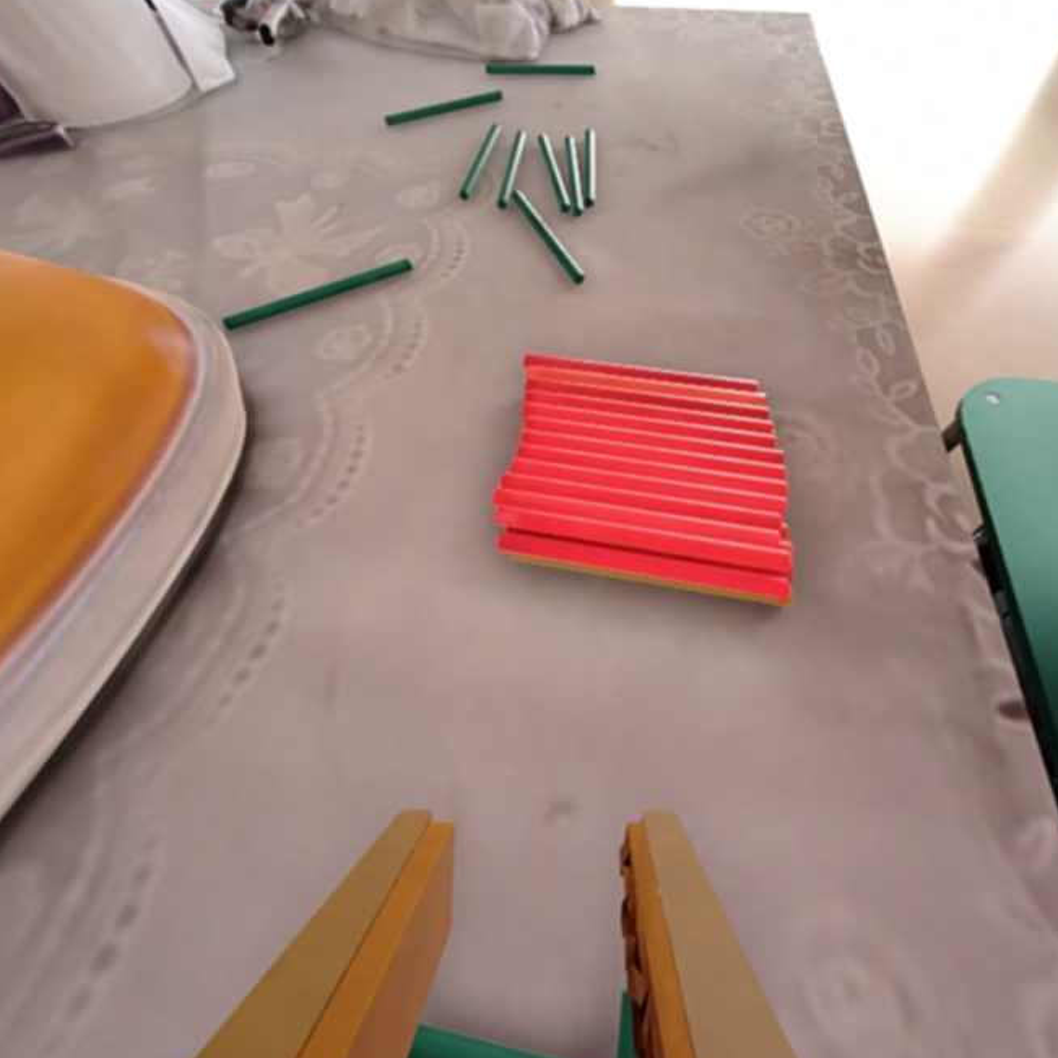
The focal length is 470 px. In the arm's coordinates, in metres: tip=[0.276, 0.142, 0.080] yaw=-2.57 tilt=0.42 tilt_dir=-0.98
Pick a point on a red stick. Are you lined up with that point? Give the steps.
Red stick: at (662, 538)
Spot straight below the gripper: (558, 833)
Gap right in the picture ≈ 0.025 m
Gap up in the picture ≈ 0.060 m
Picture right, in the arm's axes = (cos(yaw), sin(yaw)) = (cos(-2.57), sin(-2.57)) = (-0.841, -0.541)
Picture up, in the arm's axes = (-sin(yaw), cos(yaw)) = (0.541, -0.841)
Move = gap right * picture right + gap up * picture up = 0.025 * (-0.841, -0.541) + 0.060 * (0.541, -0.841) = (0.011, -0.064) m
Target = tip + move = (0.276, 0.142) + (0.011, -0.064) = (0.287, 0.078) m
Length of the move = sqrt(0.011^2 + (-0.064)^2) = 0.065 m
Lined up (within 0.02 m)? 0.065 >= 0.02, so no
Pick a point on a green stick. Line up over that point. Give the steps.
Green stick: at (275, 307)
Spot straight below the gripper: (558, 833)
Gap right in the picture ≈ -0.116 m
Gap up in the picture ≈ 0.165 m
Picture right, in the arm's axes = (cos(yaw), sin(yaw)) = (cos(-2.57), sin(-2.57)) = (-0.841, -0.541)
Picture up, in the arm's axes = (-sin(yaw), cos(yaw)) = (0.541, -0.841)
Move = gap right * picture right + gap up * picture up = -0.116 * (-0.841, -0.541) + 0.165 * (0.541, -0.841) = (0.187, -0.076) m
Target = tip + move = (0.276, 0.142) + (0.187, -0.076) = (0.463, 0.066) m
Length of the move = sqrt(0.187^2 + (-0.076)^2) = 0.202 m
Already lined up (within 0.02 m)? 0.202 >= 0.02, so no
